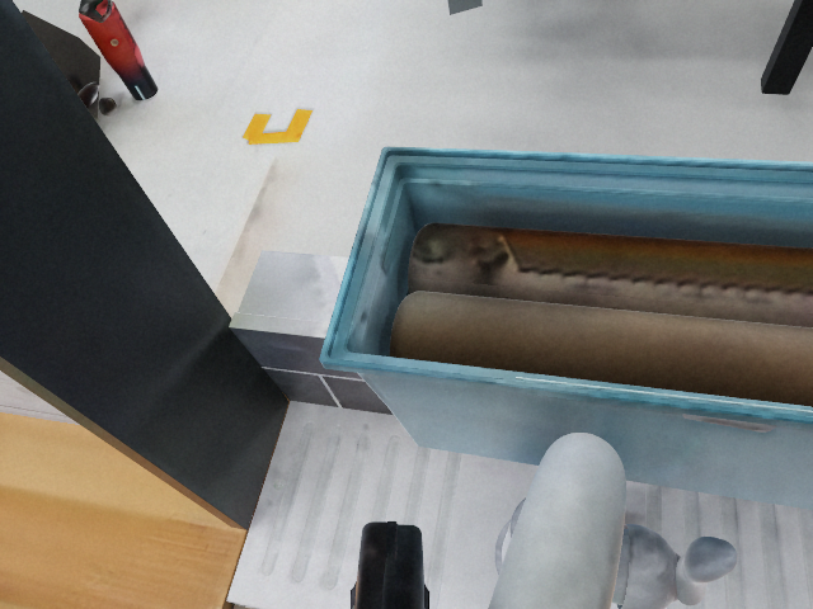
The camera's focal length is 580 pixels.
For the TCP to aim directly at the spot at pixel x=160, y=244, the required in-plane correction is 10 centimeters to the left and 7 centimeters up.
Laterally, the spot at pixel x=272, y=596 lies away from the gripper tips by 7 centimeters to the left.
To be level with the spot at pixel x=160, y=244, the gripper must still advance 11 centimeters.
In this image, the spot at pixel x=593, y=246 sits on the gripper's right.
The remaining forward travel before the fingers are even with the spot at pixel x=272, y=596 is 17 centimeters.
